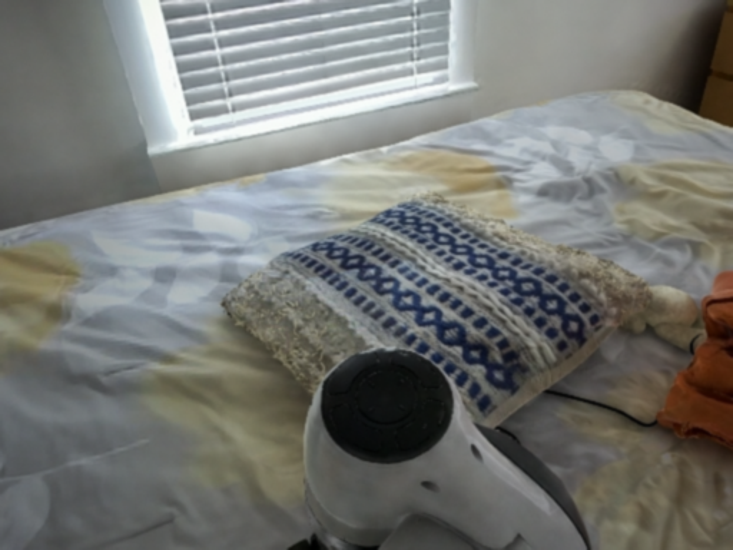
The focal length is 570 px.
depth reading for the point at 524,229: 110 cm
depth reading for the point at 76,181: 164 cm
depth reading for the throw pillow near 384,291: 80 cm
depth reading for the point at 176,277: 105 cm
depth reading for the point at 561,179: 122 cm
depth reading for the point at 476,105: 202 cm
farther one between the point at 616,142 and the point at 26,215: The point at 26,215
